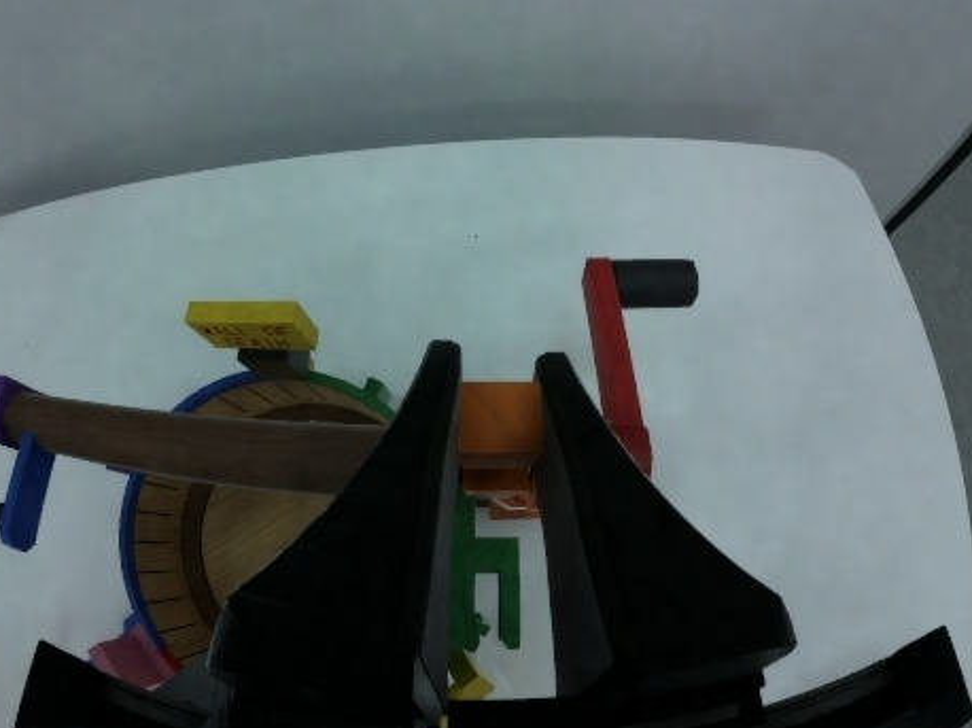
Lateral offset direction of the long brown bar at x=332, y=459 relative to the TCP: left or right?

left

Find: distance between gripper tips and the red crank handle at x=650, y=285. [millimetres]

110

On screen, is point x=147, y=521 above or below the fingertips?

below

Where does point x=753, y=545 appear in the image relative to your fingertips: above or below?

below

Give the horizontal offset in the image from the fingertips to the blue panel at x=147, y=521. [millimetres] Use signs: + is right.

-194

